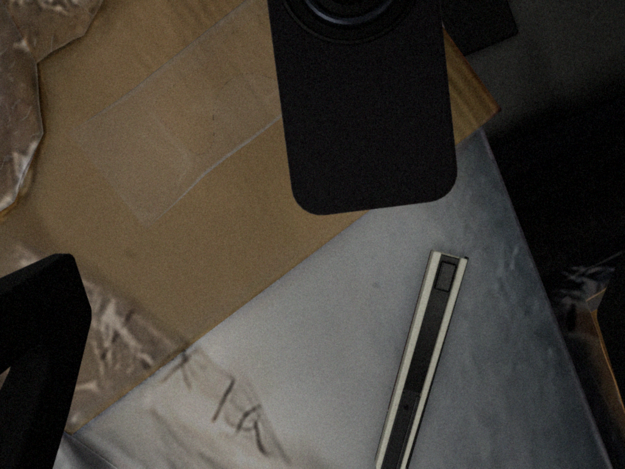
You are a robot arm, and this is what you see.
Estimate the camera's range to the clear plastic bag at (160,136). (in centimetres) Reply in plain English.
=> Looking through the camera, the clear plastic bag at (160,136) is about 26.3 centimetres away.
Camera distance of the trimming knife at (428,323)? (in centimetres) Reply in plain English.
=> From the lens, the trimming knife at (428,323) is about 29.1 centimetres away.
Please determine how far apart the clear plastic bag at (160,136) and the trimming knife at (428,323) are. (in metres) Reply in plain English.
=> The segment joining the clear plastic bag at (160,136) and the trimming knife at (428,323) has a length of 0.171 metres.
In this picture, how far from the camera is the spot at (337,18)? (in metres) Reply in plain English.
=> Relative to the camera, the spot at (337,18) sits at a depth of 0.139 metres.
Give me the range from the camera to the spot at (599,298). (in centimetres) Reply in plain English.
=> From the viewpoint of this photo, the spot at (599,298) is 42.0 centimetres away.
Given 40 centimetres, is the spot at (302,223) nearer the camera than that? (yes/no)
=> yes
